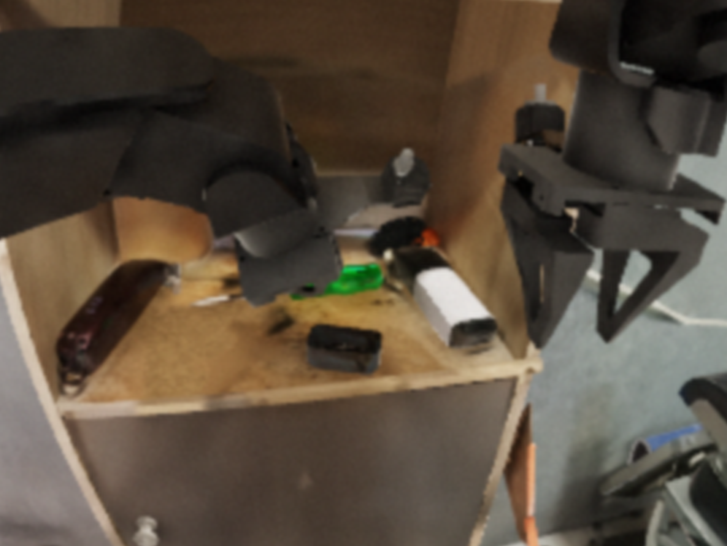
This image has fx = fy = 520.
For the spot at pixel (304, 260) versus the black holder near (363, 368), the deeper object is the black holder near (363, 368).
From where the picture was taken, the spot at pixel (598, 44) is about 17.7 cm away.
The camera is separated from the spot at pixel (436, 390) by 39.6 cm.
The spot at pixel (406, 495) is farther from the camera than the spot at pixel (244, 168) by 21.3 cm.
